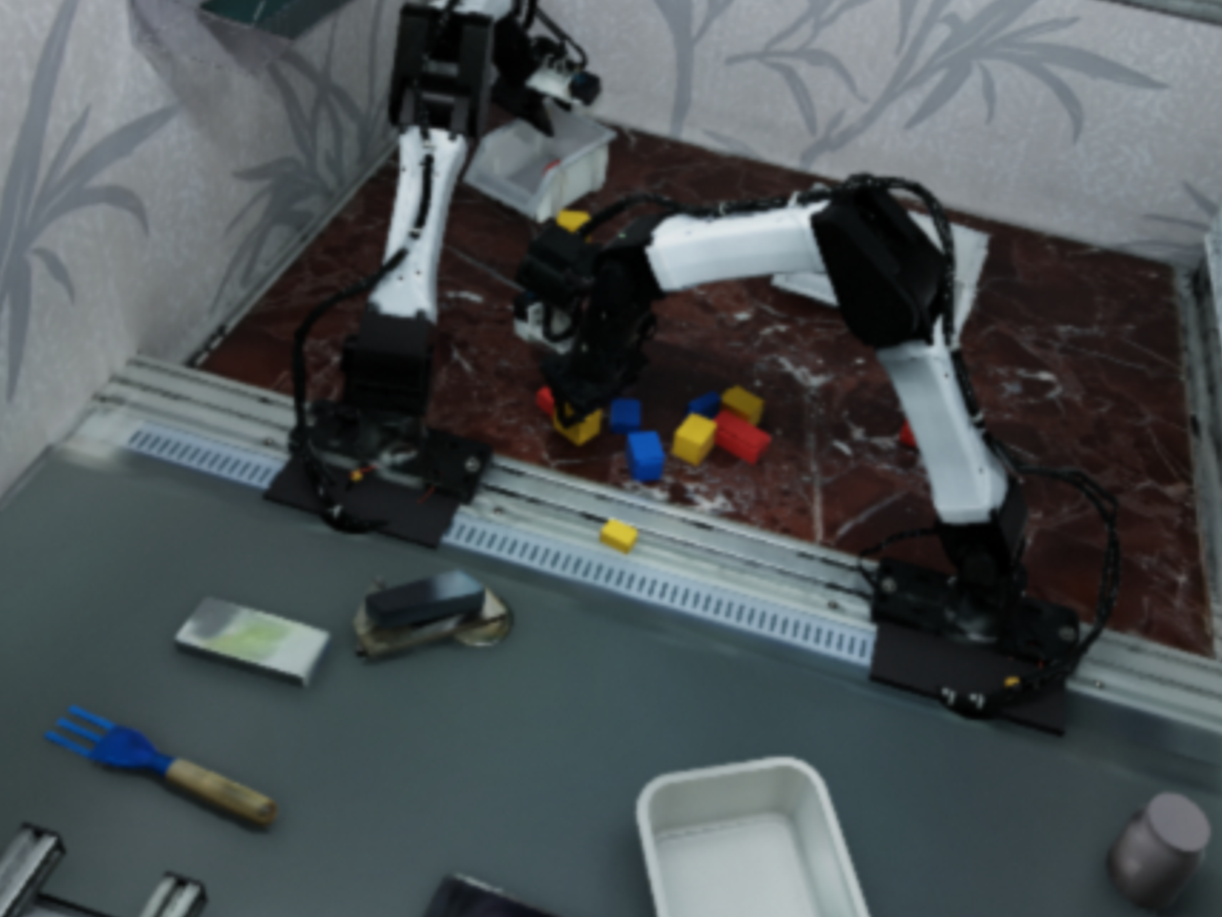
The length of the jar near x=1143, y=867 is what (mm)?
Answer:
99 mm, roughly.
Could you estimate how far the flat white box near x=209, y=638 is from the camera (mm)?
Answer:
About 1057 mm from the camera.
What's the 3D distance the flat white box near x=209, y=638 to the jar near x=1143, y=867 (mm)?
Answer:
The distance is about 794 mm.
